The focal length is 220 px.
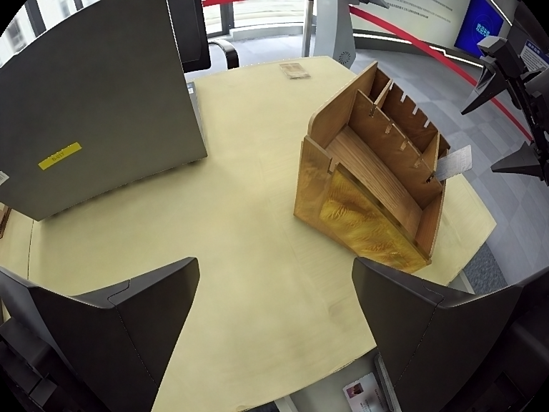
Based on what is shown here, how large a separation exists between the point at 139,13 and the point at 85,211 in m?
0.299

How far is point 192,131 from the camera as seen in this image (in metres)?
0.244

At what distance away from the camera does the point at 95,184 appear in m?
0.246

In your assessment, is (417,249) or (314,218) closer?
(417,249)

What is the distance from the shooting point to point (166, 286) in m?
0.063

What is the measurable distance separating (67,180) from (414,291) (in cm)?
36.3

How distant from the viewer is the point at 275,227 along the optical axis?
10.12 inches

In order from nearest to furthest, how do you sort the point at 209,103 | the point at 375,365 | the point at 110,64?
the point at 110,64, the point at 375,365, the point at 209,103

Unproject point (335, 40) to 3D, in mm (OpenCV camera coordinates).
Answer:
(341, -924, 967)

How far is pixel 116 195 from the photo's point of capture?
276mm

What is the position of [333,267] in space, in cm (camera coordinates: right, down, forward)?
(6.5, 6.7, 23.3)

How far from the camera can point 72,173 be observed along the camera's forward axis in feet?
0.668

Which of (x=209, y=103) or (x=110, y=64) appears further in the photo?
(x=209, y=103)

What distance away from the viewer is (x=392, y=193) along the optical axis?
23.4 cm

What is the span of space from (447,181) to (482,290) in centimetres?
123.8

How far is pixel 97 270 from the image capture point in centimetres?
21.7

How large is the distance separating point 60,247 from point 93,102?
244 mm
